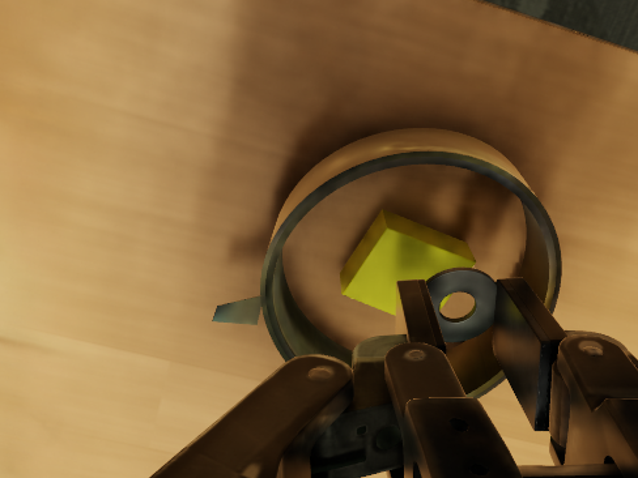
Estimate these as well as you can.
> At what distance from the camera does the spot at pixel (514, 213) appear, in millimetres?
The camera is 199 millimetres from the spot at pixel (514, 213).
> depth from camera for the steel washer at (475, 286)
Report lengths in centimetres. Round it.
It's about 17 centimetres away.
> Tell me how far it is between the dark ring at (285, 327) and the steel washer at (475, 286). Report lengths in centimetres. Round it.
Best guess: 6 centimetres.
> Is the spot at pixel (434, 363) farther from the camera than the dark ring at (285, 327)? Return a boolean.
false
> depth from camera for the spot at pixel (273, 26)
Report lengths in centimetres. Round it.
Estimated at 17 centimetres.
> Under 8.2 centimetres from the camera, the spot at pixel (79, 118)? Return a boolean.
false
